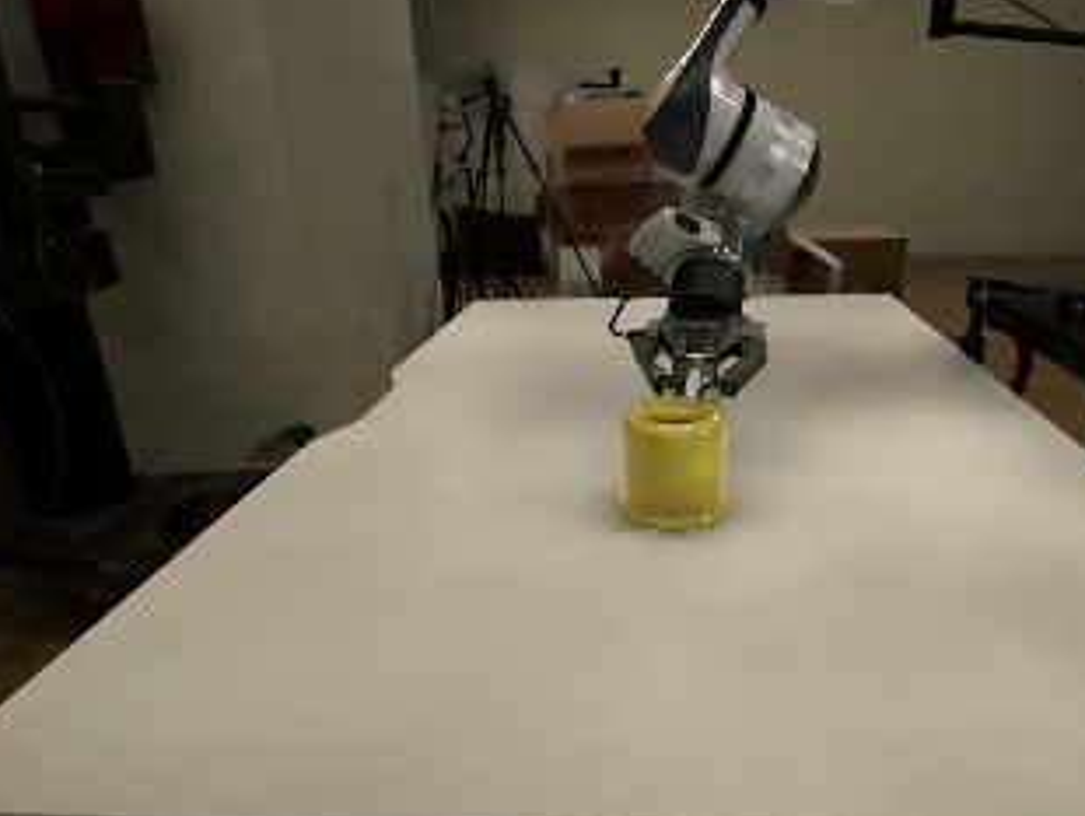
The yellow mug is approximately 8.2 centimeters in width.
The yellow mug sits 59.6 centimeters from the camera.
